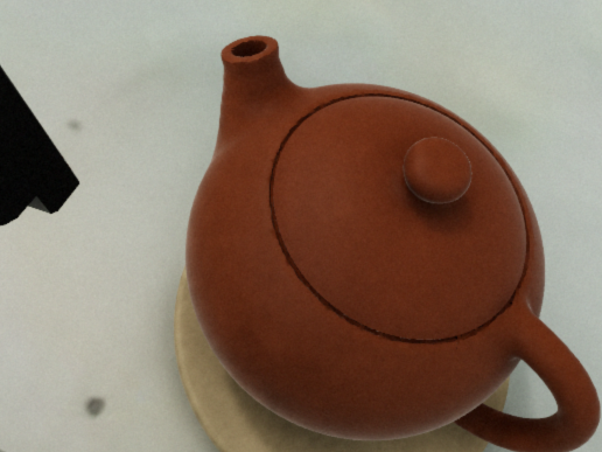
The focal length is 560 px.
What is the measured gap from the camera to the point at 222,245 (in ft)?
0.37

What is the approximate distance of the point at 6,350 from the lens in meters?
0.15

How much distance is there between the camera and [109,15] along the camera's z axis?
0.671 feet

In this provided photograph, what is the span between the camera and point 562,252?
0.21 meters

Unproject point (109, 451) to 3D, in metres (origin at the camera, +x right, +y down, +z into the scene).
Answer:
(-0.049, 0.058, 0.146)

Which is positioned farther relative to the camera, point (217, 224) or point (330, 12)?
point (330, 12)

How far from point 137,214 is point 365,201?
9.2 cm

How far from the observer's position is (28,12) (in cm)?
19.7

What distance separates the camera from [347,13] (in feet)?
0.77

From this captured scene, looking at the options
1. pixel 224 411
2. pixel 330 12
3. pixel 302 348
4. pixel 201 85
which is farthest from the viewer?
pixel 330 12

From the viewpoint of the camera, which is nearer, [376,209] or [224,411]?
[376,209]

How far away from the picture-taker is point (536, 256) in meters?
0.12

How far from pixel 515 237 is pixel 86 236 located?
0.394 feet

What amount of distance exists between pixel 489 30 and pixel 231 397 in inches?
7.81

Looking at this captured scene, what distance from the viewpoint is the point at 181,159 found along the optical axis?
187 millimetres

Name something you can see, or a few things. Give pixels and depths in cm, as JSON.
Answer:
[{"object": "brown teapot", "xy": [299, 341], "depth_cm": 10.6}, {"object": "teapot lid", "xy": [380, 213], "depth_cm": 10.7}]

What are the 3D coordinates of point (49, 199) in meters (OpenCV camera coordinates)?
(-0.028, -0.003, 0.064)

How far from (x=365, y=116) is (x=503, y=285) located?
0.04m
